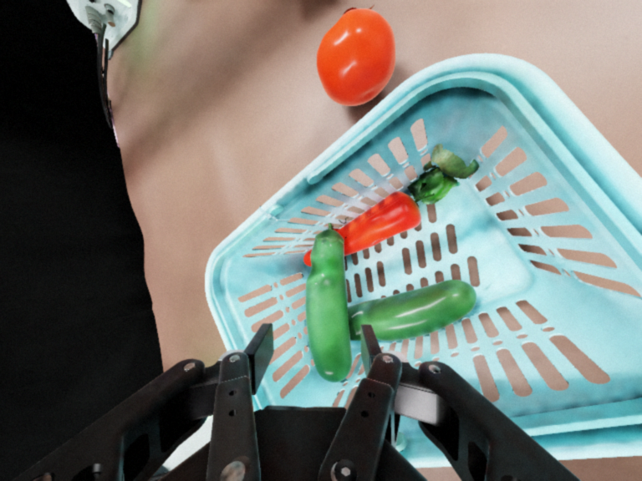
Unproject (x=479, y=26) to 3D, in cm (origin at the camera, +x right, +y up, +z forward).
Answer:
(16.2, 21.9, 22.4)

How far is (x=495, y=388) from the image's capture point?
23.6cm

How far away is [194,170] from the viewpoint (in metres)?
0.447

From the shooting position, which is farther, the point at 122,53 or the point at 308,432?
the point at 122,53

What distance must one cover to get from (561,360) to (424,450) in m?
0.097

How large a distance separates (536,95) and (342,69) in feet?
0.552

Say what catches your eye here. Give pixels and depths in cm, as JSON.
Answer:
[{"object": "carrot", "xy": [390, 211], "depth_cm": 22.9}, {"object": "green cucumber", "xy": [319, 306], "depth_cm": 23.8}, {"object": "blue shopping basket", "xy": [567, 140], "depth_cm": 9.6}, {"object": "tomato", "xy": [365, 42], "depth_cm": 19.7}]

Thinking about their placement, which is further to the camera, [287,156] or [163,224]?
[163,224]

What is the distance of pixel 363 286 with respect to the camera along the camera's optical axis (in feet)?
0.968

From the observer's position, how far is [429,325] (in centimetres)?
22.1

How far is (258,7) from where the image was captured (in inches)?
13.81

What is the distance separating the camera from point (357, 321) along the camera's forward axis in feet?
0.868

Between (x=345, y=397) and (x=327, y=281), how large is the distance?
0.112 m

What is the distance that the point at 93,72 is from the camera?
59.4 cm

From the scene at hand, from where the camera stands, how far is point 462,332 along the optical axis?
0.680 feet

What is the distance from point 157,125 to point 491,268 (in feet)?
2.245

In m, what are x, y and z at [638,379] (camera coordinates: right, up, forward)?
(0.144, -0.063, 0.099)

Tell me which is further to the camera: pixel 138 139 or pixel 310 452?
pixel 138 139
